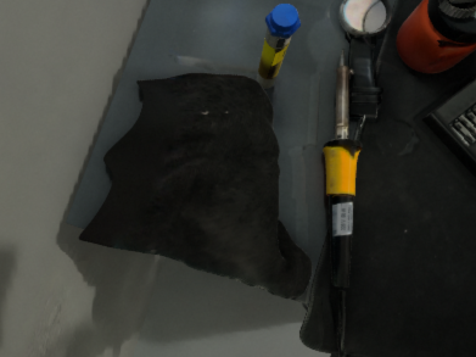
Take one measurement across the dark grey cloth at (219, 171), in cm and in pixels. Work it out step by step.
Actual span ~ 17.1 cm
Opposite edges: (192, 268), (246, 76)
Span in the image = sqrt((246 - 192)**2 + (268 - 76)**2) = 199 px
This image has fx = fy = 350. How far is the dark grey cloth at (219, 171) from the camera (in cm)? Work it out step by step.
Distance from the camera = focal length * actual span / span in the image = 350 * 17.1 / 199 = 30.1 cm
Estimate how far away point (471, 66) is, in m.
0.335
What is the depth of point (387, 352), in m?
0.301
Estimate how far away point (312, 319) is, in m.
0.301
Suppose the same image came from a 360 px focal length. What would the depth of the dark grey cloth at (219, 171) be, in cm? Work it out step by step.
Distance from the camera = focal length * actual span / span in the image = 360 * 17.1 / 199 = 30.9 cm
